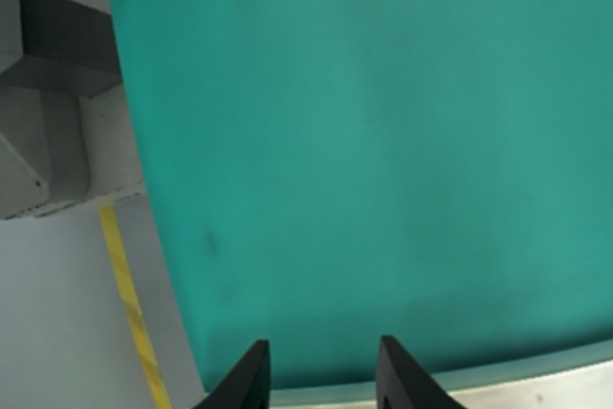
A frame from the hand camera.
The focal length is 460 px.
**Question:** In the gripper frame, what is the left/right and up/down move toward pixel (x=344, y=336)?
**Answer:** 1.1 cm right / 5.0 cm down

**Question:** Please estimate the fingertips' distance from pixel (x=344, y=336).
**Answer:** 8.3 cm

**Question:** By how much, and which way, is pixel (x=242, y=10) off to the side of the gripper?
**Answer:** 3.7 cm left

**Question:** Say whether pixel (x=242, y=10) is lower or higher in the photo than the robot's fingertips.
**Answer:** higher

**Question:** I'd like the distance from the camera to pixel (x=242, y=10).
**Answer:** 19.1 cm

